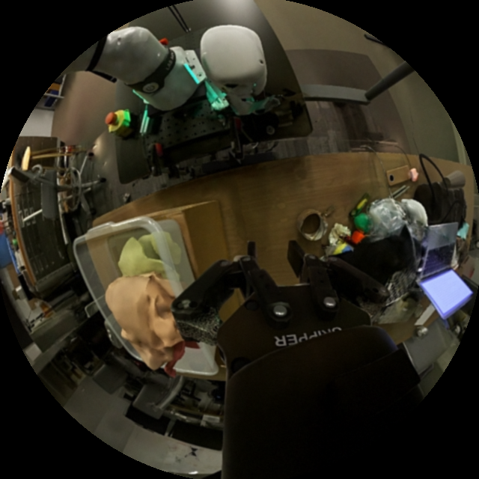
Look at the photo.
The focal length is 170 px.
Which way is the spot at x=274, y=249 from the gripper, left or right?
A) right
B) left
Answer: A
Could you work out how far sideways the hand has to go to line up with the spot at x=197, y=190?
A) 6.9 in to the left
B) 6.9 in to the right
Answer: A
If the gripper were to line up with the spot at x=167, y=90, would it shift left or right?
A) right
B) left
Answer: B
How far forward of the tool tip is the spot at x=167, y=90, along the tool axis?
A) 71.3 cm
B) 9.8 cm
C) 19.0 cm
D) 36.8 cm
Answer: C
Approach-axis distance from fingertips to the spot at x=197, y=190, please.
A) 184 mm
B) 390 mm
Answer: B
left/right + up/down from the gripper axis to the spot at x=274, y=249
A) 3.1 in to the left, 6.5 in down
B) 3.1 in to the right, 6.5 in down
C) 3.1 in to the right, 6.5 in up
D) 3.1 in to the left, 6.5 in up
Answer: B
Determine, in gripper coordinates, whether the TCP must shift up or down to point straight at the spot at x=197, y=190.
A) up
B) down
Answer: A
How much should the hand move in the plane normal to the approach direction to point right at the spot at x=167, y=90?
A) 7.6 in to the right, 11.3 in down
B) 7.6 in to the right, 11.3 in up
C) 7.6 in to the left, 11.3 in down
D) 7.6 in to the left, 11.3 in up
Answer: D
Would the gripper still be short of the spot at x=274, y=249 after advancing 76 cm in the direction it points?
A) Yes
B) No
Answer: B
